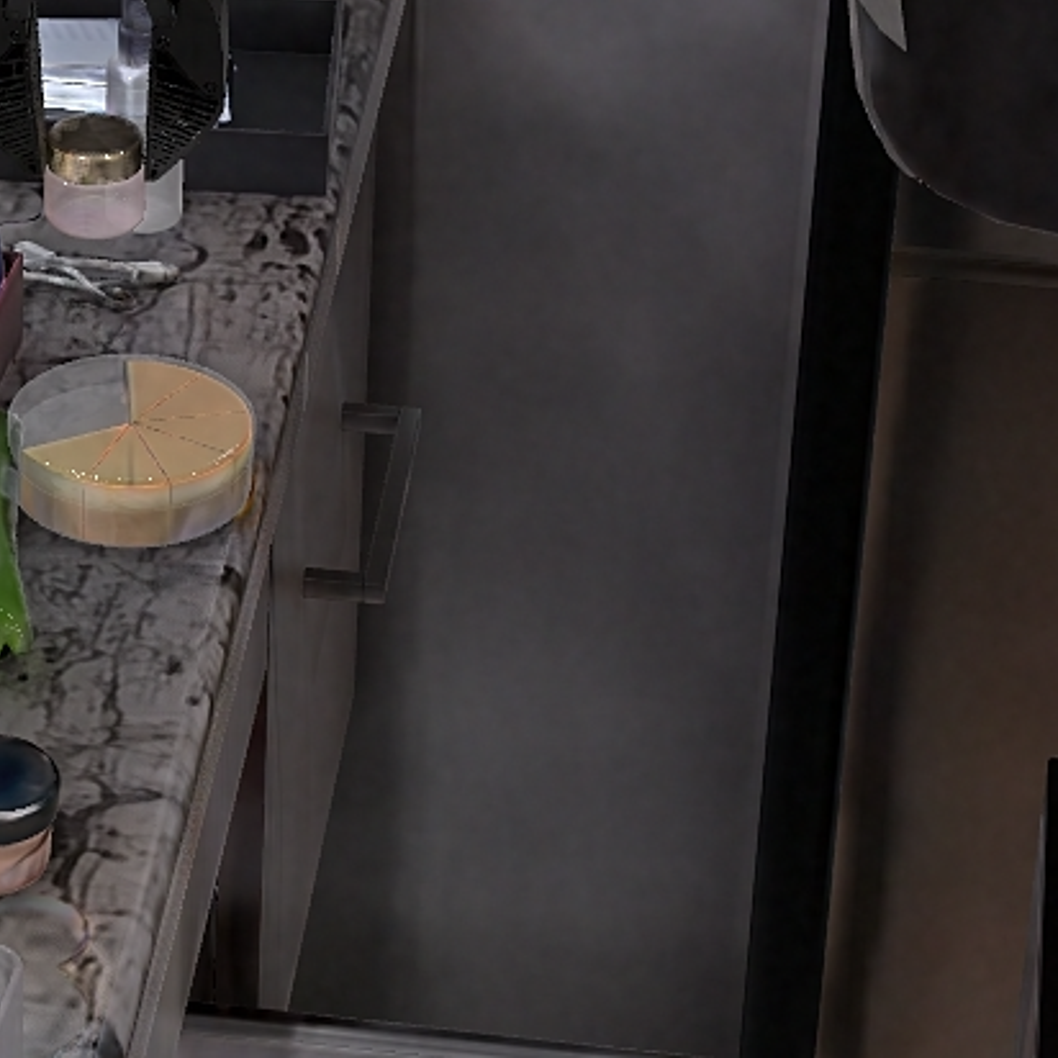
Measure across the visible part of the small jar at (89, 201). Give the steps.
Physical span ≈ 3.6 cm
Edge pixels: (43, 201), (145, 201)
Span in the image = 145 - 43 = 102 px
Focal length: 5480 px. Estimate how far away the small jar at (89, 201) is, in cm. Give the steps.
Depth = focal length * physical span / span in the image = 5480 * 3.6 / 102 = 193.4 cm
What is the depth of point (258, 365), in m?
2.000
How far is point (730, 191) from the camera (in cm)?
240.5
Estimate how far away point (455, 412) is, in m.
2.483
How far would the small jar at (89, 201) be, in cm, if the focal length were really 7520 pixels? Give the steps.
Depth = focal length * physical span / span in the image = 7520 * 3.6 / 102 = 265.4 cm
